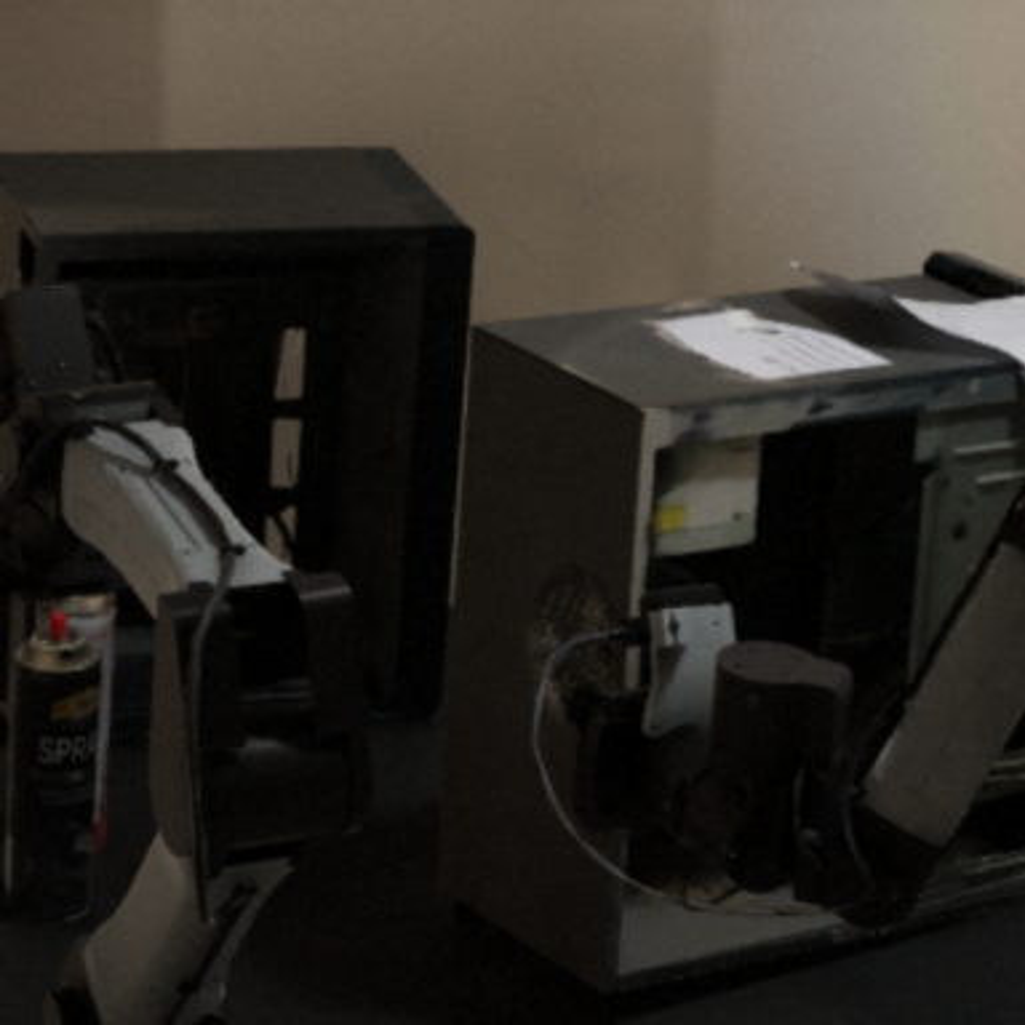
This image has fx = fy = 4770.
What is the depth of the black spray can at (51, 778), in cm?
292.0
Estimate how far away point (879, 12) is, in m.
3.29
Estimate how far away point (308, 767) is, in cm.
225.3
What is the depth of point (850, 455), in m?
2.88
